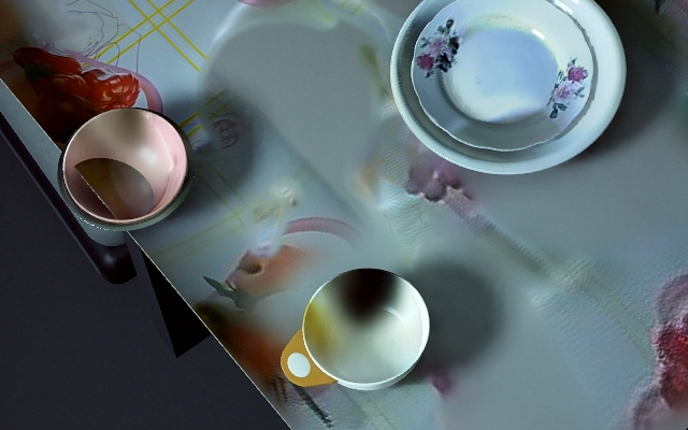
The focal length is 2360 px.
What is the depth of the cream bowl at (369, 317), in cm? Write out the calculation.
Actual size ≈ 10.8 cm
Edge pixels: (306, 308), (415, 365)
Size in pixels = √((415 - 306)² + (365 - 308)²) = 123 px
Depth = focal length × actual size / size in pixels = 2360 × 10.8 / 123 = 207.2 cm
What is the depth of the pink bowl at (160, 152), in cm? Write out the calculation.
Actual size ≈ 10.8 cm
Edge pixels: (63, 165), (186, 165)
Size in pixels = 186 - 63 = 123 px
Depth = focal length × actual size / size in pixels = 2360 × 10.8 / 123 = 207.2 cm
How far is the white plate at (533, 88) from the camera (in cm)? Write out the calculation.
Actual size ≈ 16.3 cm
Edge pixels: (411, 75), (593, 75)
Size in pixels = 593 - 411 = 182 px
Depth = focal length × actual size / size in pixels = 2360 × 16.3 / 182 = 211.4 cm
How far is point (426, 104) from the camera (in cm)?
211.0
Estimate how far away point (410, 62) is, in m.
2.130
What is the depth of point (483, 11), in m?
2.153
